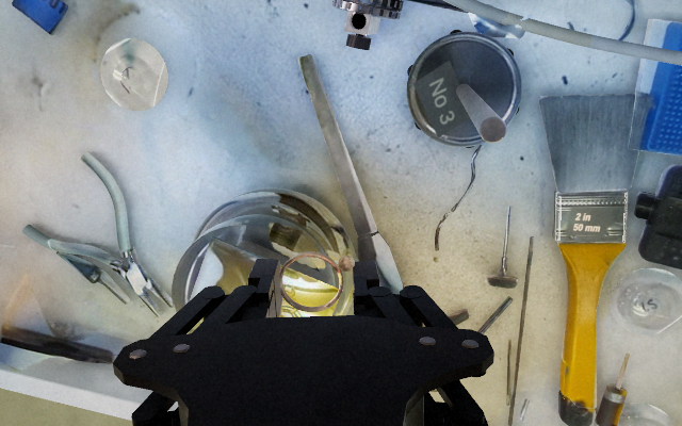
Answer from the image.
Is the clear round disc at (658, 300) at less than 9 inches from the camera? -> no
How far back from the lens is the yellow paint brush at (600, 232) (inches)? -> 15.5 inches, roughly.
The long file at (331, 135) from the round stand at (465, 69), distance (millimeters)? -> Close to 98 millimeters.
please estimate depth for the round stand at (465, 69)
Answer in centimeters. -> 38.1 centimeters or so.
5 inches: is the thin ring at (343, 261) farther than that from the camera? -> yes
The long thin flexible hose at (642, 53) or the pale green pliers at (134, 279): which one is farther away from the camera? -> Probably the pale green pliers.
